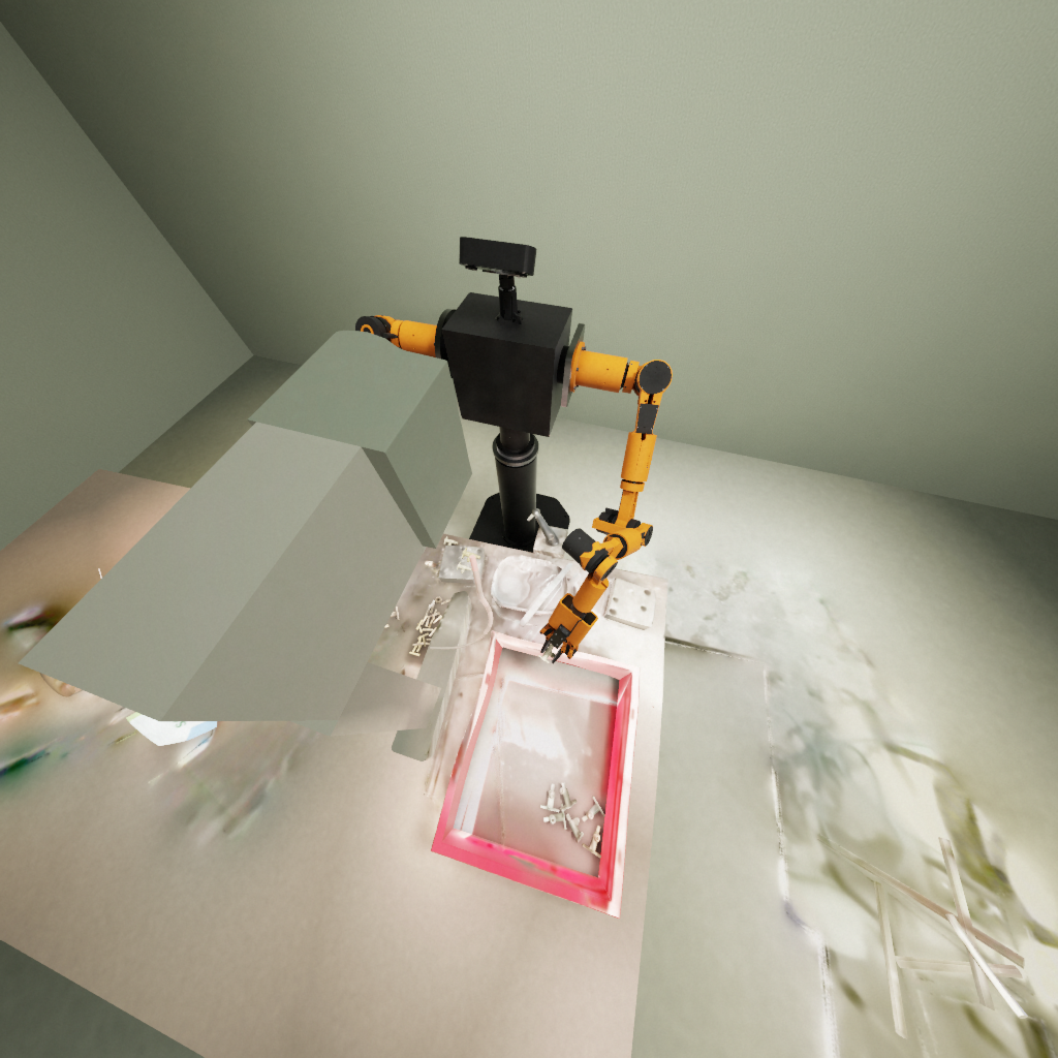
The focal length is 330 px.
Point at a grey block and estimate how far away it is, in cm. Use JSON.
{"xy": [449, 566], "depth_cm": 114.3}
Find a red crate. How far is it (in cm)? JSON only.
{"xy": [509, 836], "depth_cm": 79.5}
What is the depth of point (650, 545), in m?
2.13
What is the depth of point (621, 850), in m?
0.71
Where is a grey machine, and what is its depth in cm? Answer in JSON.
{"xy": [314, 578], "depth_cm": 35.7}
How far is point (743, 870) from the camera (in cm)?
137.9
